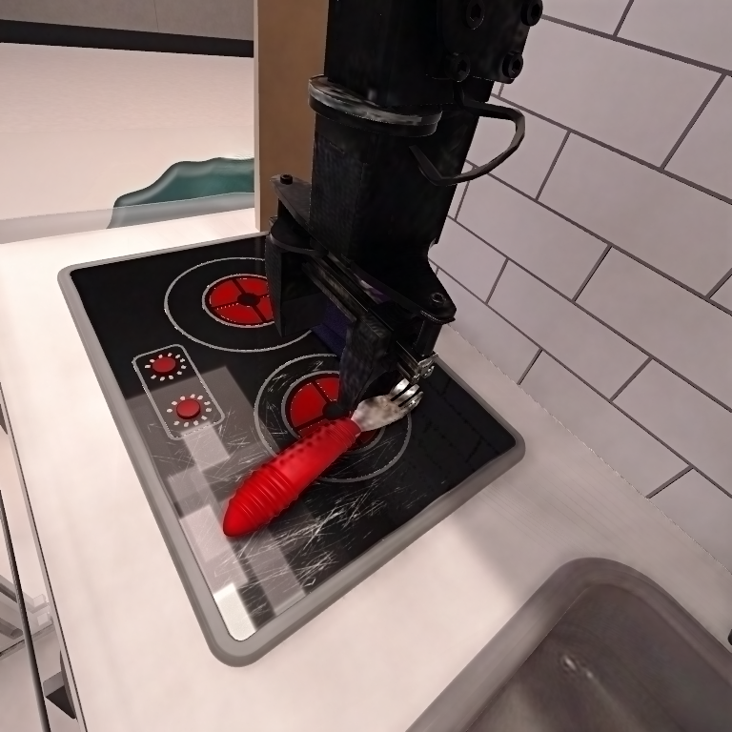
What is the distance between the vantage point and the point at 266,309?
0.29 metres

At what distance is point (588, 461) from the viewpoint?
25.2cm

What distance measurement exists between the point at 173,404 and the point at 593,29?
0.892 feet

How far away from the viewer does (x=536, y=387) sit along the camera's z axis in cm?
27.6

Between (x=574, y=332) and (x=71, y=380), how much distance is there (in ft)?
0.94

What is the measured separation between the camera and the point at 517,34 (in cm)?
10.6

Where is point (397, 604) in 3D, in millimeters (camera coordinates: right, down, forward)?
(14, 103, 178)

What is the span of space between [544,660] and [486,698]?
0.09 meters

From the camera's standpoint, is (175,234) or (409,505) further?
(175,234)

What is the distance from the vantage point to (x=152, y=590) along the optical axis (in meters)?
0.17

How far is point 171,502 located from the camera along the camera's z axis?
187 mm

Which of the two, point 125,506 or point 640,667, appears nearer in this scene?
point 125,506

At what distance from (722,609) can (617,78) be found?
0.26 metres

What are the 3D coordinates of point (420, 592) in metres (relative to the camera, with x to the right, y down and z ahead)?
(0.024, 0.100, 0.183)

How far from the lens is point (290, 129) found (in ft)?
1.06

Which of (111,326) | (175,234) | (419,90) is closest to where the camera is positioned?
(419,90)

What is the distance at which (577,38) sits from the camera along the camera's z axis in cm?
19.3

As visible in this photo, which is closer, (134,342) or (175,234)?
(134,342)

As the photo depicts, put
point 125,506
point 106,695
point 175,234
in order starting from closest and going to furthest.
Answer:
point 106,695, point 125,506, point 175,234

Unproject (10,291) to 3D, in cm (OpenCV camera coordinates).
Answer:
(-22.8, -4.8, 26.5)

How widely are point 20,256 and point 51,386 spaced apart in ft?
0.43

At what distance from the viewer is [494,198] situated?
255 millimetres

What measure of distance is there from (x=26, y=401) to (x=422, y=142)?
22.9 cm
